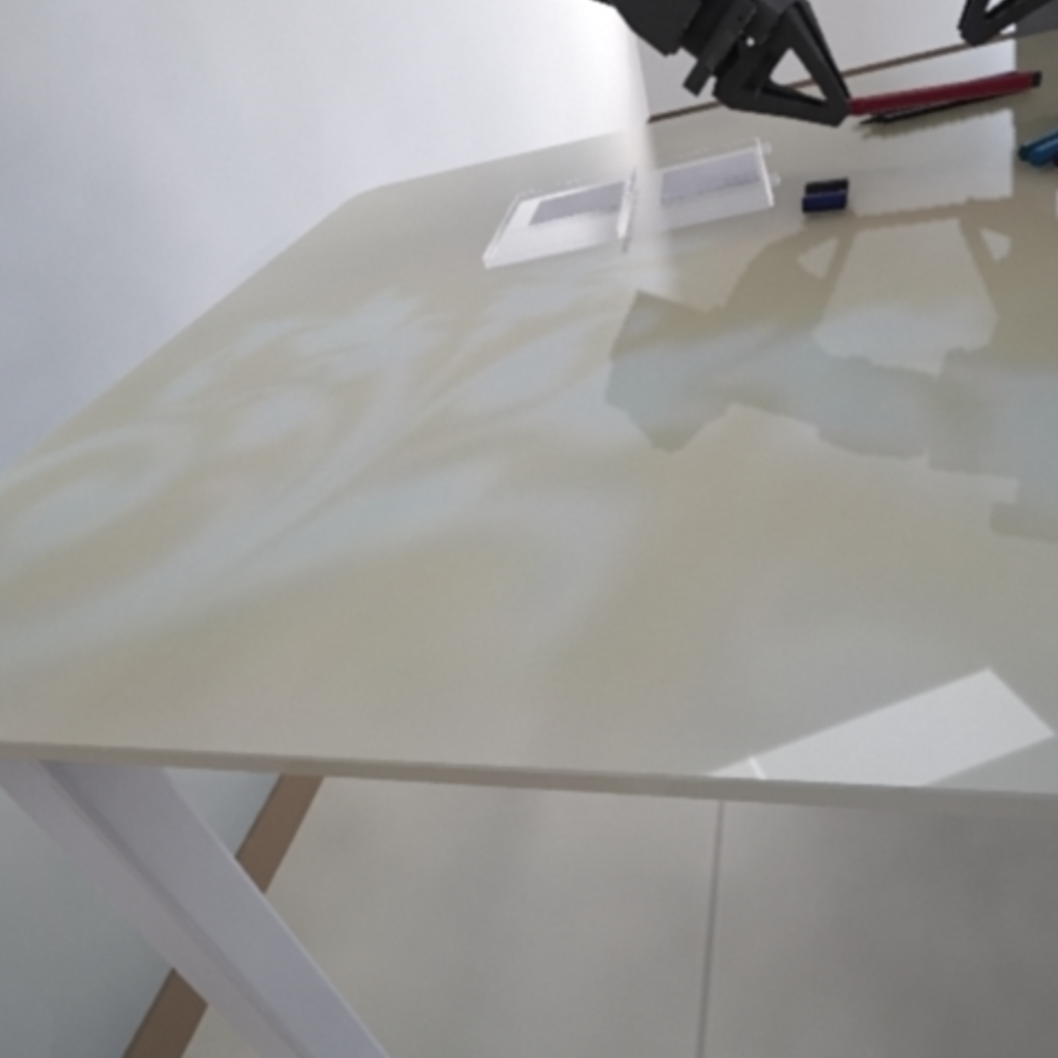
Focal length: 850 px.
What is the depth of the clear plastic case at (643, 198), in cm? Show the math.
True span ≈ 21.4 cm
Opposite edges: (497, 231), (766, 171)
Span in the image = sqrt((766 - 497)^2 + (231 - 171)^2) = 276 px
Depth = focal length * true span / span in the image = 850 * 21.4 / 276 = 65.9 cm
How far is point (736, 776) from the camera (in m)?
0.23
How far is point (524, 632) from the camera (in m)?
0.29
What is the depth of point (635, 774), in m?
0.23
